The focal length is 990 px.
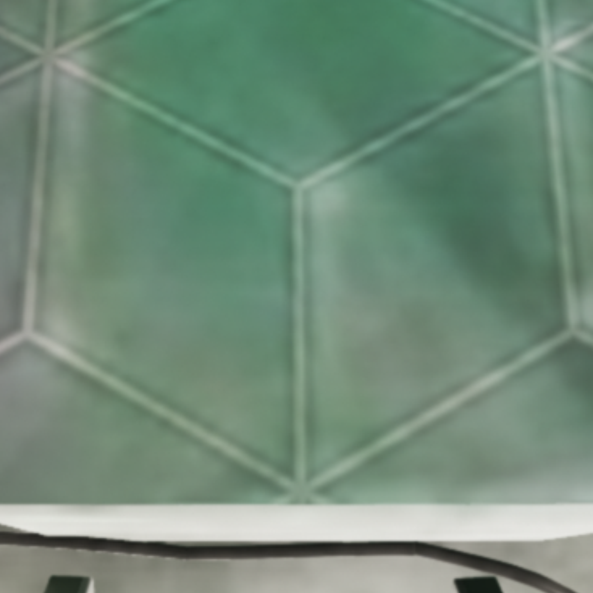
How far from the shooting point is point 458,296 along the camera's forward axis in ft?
0.45

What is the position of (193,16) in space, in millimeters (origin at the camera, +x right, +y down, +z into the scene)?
(-16, -43, 150)

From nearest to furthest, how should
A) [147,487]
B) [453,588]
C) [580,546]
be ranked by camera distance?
[147,487]
[453,588]
[580,546]

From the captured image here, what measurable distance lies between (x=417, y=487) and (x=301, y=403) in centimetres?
1.9

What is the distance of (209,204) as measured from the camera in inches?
5.56

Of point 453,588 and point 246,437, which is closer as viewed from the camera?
point 246,437

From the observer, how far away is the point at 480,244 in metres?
0.14

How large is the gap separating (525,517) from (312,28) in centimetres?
8.2

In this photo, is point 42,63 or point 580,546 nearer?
point 42,63

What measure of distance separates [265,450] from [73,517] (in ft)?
0.12

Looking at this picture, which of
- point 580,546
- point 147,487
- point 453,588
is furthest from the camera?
point 580,546

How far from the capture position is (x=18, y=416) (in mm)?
132

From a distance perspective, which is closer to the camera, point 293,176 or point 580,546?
point 293,176

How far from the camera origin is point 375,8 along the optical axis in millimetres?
151

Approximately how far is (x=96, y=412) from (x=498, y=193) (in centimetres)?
6.5

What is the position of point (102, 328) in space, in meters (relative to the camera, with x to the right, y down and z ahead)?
(-0.027, 0.004, 0.135)

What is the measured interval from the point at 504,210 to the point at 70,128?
6.4 cm

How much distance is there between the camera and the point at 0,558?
23.3cm

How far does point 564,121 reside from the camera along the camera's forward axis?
0.15m

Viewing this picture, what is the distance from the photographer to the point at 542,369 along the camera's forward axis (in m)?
0.14

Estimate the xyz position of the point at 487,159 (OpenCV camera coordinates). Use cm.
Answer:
(2.8, -2.0, 14.4)

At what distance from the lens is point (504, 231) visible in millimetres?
141
